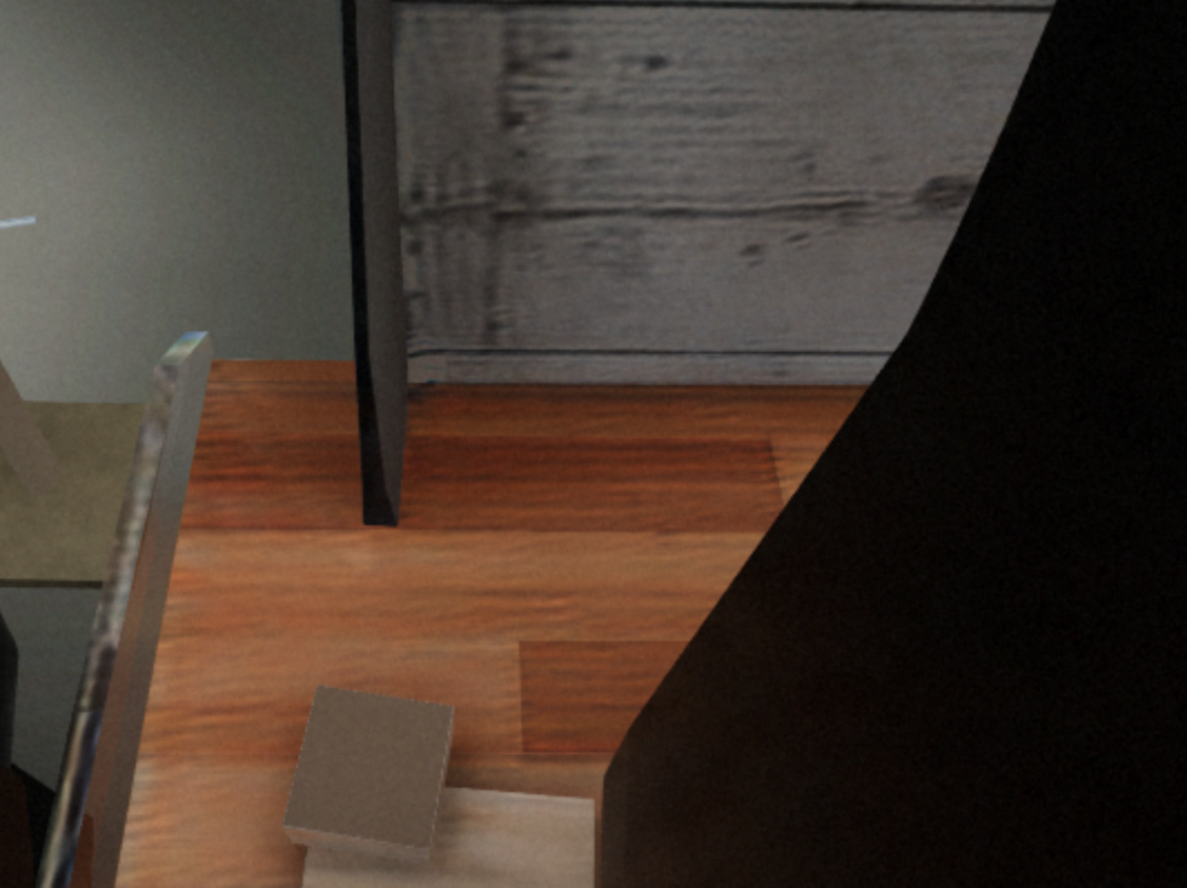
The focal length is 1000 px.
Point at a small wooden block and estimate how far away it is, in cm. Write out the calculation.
Position in the image: (366, 751)
Endpoints: (355, 852), (382, 694)
Apparent span = √((382 − 355)² + (852 − 694)²) = 160 px
Real span ≈ 3.1 cm
Distance = focal length × real span ÷ apparent span = 1000 × 3.1 ÷ 160 = 19.4 cm
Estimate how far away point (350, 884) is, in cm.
20.3
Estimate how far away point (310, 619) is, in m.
0.250
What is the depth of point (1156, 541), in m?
0.022
